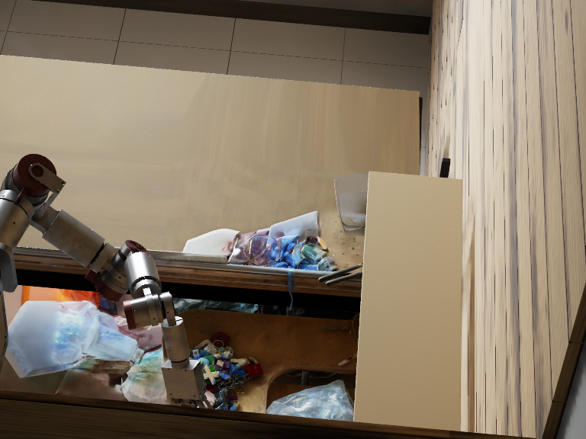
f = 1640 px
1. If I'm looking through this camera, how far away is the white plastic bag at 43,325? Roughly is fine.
About 465 cm from the camera.
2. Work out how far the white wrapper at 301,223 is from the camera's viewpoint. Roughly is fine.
About 417 cm from the camera.
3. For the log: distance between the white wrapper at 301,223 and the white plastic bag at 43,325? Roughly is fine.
Approximately 92 cm.
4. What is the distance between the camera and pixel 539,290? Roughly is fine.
I'd say 248 cm.
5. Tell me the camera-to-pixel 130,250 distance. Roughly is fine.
The depth is 380 cm.
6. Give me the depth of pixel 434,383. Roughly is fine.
Pixel 434,383 sits about 328 cm away.
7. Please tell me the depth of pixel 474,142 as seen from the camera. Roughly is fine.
I'd estimate 378 cm.
